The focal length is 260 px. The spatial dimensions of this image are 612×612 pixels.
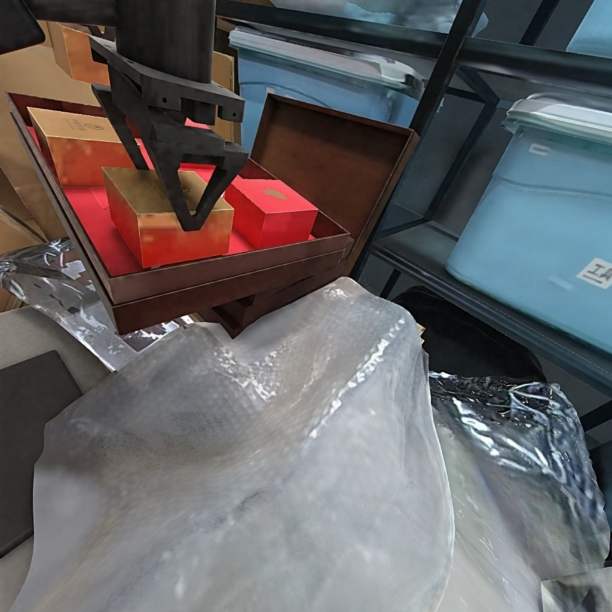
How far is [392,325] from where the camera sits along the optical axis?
0.28 m

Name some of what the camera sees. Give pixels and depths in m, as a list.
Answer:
- brown container (228, 282): 0.240 m
- gold-topped box (156, 242): 0.213 m

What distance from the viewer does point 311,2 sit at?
0.48 meters

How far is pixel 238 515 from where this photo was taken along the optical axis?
0.17 metres

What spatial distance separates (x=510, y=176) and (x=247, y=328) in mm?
456

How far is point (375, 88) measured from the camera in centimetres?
49.3

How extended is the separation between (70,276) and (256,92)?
607mm

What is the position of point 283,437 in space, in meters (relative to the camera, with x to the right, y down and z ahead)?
(-0.019, 0.111, 0.221)

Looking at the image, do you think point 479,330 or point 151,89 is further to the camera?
point 479,330

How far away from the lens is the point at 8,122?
0.42 metres

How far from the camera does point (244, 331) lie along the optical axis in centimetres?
34.9

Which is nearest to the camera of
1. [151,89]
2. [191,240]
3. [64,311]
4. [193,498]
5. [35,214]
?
[151,89]

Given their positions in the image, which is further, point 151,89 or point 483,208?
point 483,208

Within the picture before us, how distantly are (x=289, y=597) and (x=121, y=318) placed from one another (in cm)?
21.1

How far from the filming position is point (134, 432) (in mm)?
278

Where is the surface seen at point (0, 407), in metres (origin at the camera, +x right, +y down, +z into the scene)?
(-0.332, 0.110, 0.284)

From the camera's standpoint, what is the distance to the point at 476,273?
0.48 m

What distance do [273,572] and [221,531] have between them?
40 millimetres
